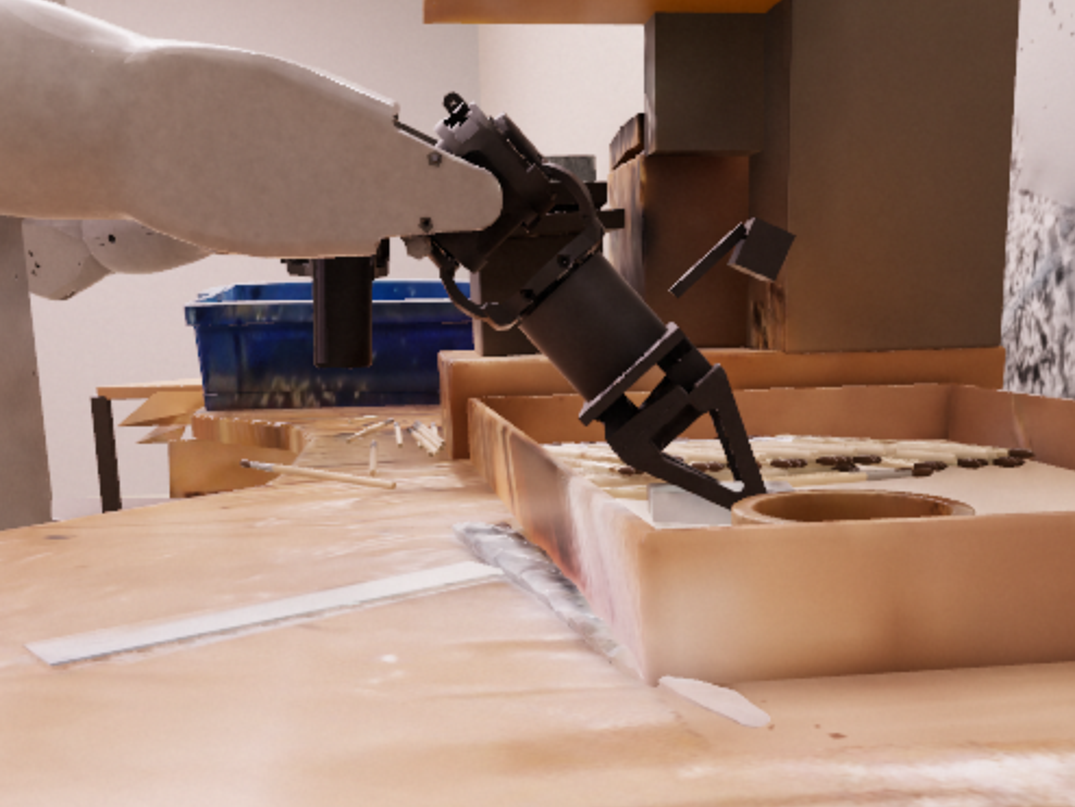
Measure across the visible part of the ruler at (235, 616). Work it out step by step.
Physical span ≈ 20.1 cm
Endpoints: (35, 655), (497, 567)
Span in pixels = √((497 − 35)² + (655 − 567)²) = 470 px
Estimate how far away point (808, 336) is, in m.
0.973
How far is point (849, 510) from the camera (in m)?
0.513
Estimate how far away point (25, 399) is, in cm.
108.7
